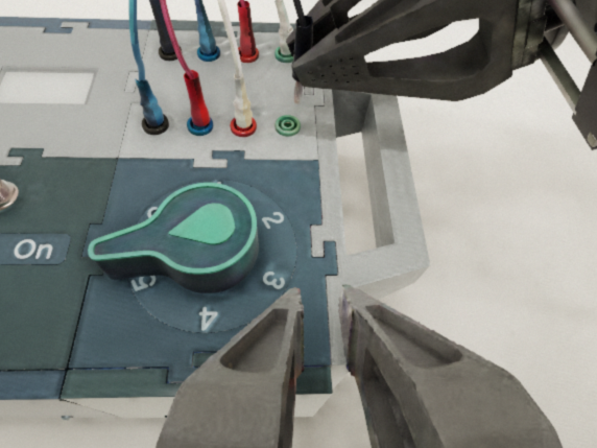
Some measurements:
For this image, determine the depth of the black wire plug near <302, 43>. 0.169 m
Depth-wise, which is further back, point <291, 423> or the blue wire plug near <149, 100>? the blue wire plug near <149, 100>
Figure out whether the white wire plug near <244, 119> or point <261, 306> is nearer the camera. point <261, 306>
I need the actual distance from the white wire plug near <244, 119> to point <523, 270>, not the on-screen one. 0.212 m
